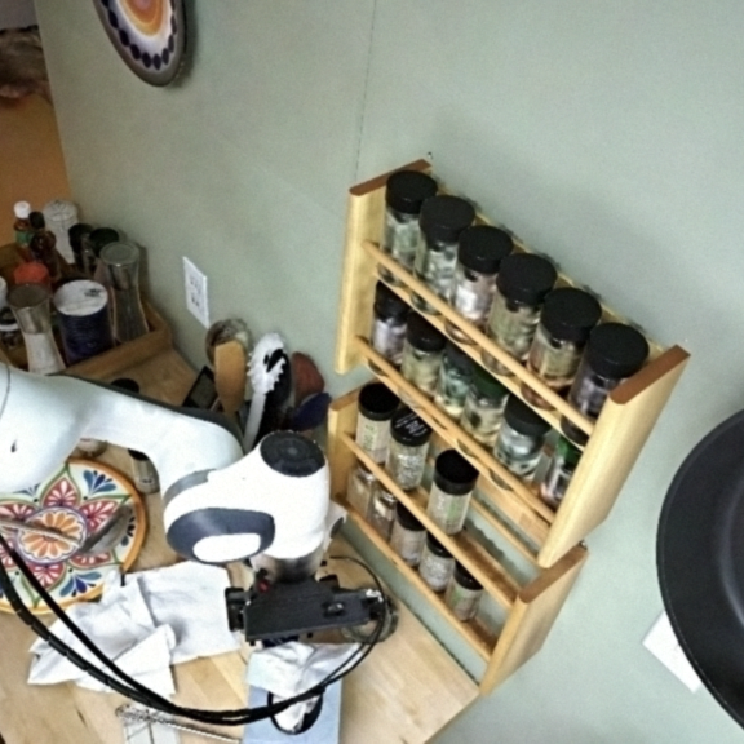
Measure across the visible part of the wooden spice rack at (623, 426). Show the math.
Real span: about 33.7 cm
Edge pixels: (343, 261), (631, 471)
Apparent span = sqrt((631 - 343)^2 + (471 - 261)^2) = 356 px
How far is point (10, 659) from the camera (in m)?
1.164
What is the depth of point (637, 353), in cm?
66.5
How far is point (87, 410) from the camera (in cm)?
82.3
